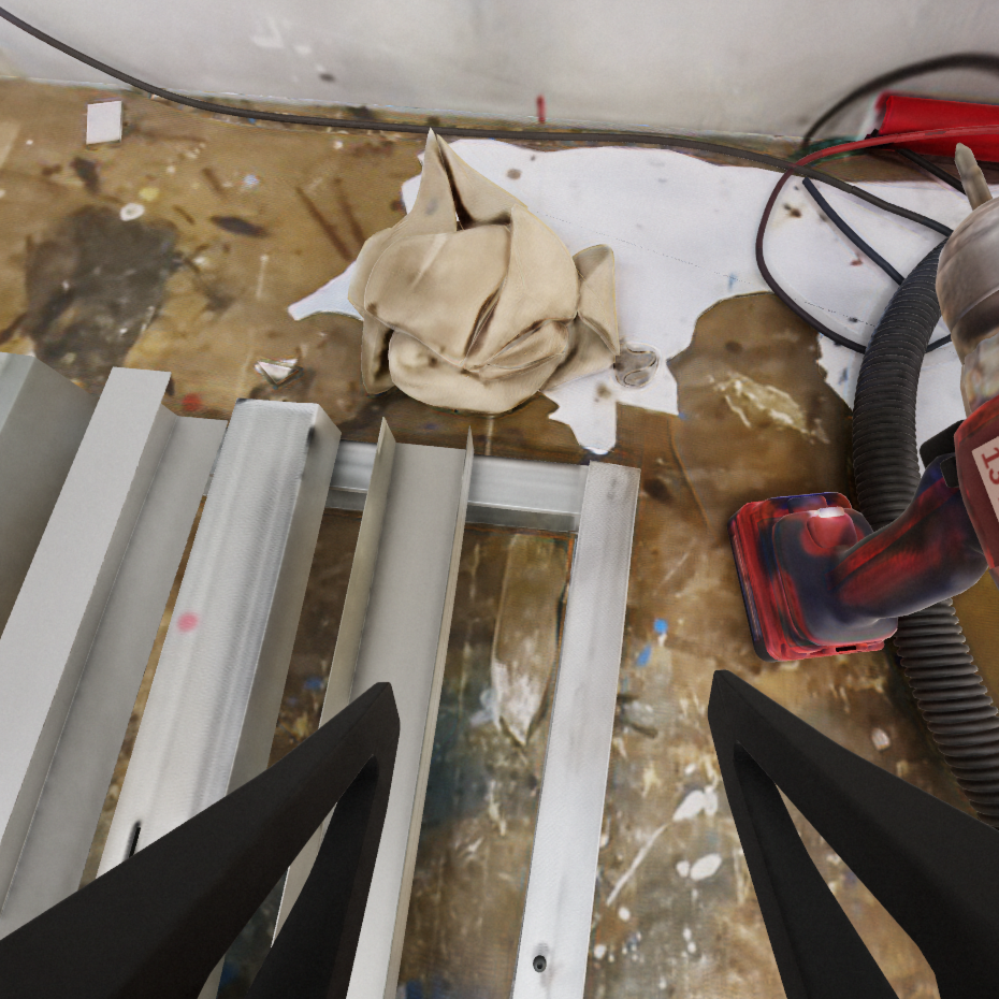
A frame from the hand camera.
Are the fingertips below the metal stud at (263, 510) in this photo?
Yes
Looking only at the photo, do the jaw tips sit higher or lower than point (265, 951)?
Higher
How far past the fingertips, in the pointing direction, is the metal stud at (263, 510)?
17.7 centimeters
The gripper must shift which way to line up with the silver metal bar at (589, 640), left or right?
Right
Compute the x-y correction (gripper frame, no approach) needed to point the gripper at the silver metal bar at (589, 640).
Right: 2.7 centimeters and down: 11.0 centimeters
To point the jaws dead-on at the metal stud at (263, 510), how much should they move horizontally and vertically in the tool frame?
Left: 15.9 centimeters and down: 3.2 centimeters
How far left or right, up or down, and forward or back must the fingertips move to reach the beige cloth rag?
Left: 4.3 centimeters, up: 7.8 centimeters and forward: 27.5 centimeters
